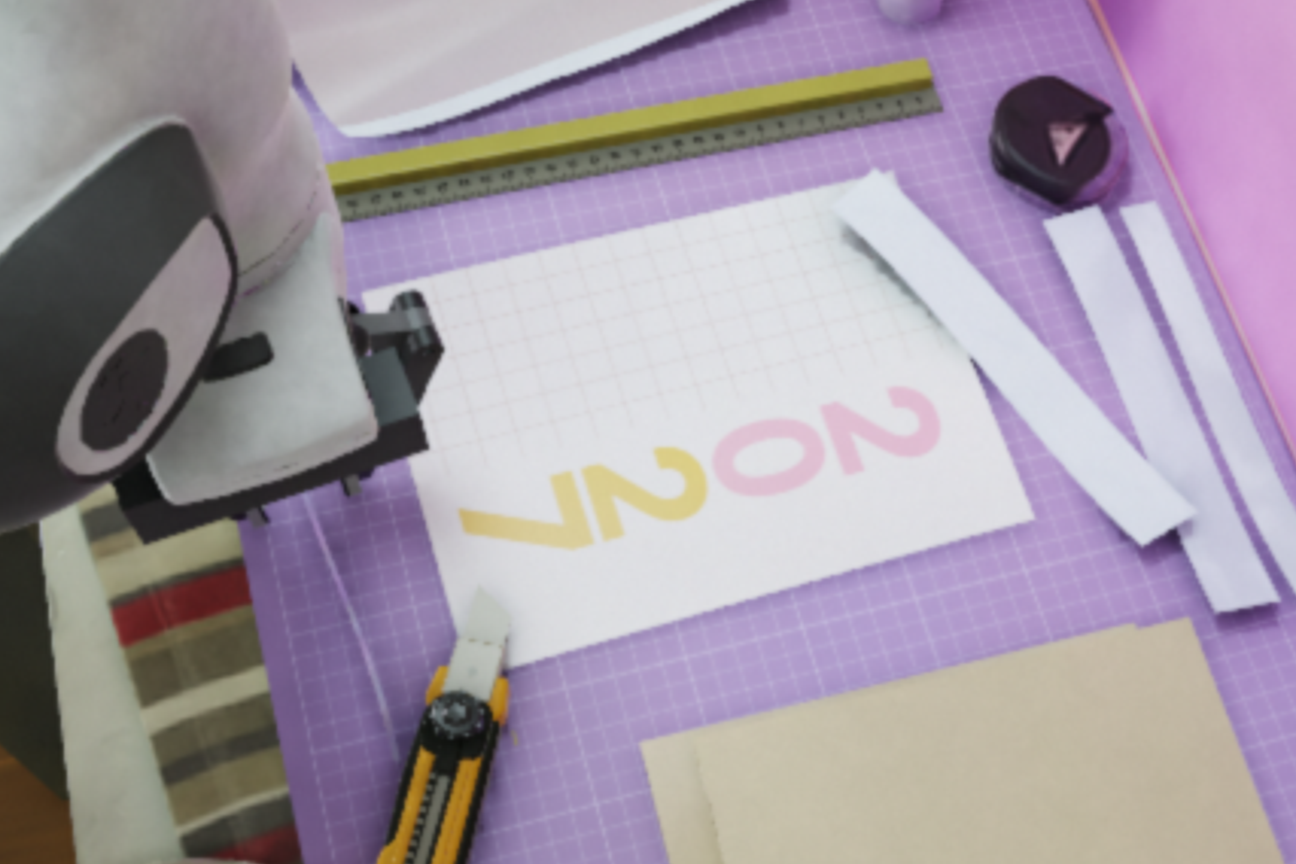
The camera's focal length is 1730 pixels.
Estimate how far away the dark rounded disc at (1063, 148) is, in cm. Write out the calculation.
Actual span ≈ 6.7 cm
Endpoints: (992, 112), (1118, 176)
Apparent span = √((1118 - 992)² + (176 - 112)²) = 141 px
Depth = focal length · actual span / apparent span = 1730 · 6.7 / 141 = 82.2 cm
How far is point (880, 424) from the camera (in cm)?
76.0
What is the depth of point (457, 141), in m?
0.79
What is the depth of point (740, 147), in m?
0.81
